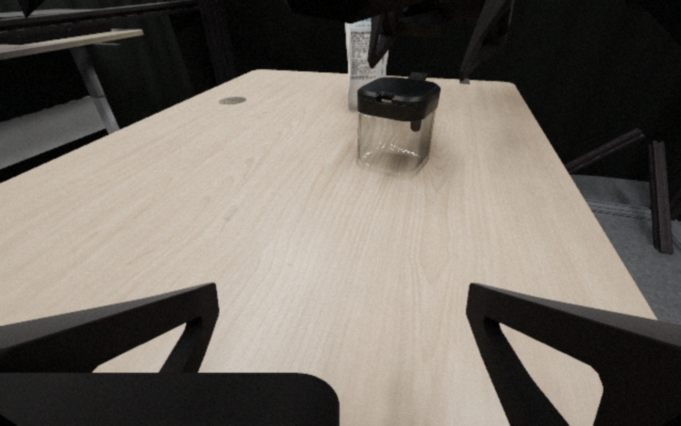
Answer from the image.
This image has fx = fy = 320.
**Question:** Fingertips: closer than 40 cm to the spot at pixel (282, 190)? True or false?
**Answer:** true

**Question:** Say how far the tool tip is from the spot at pixel (112, 185). I need it in cm.
**Answer:** 33.4

**Question:** How much further along its pointing direction must the tool tip go to reach the level of the jar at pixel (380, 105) in cm?
**Answer:** 21.0

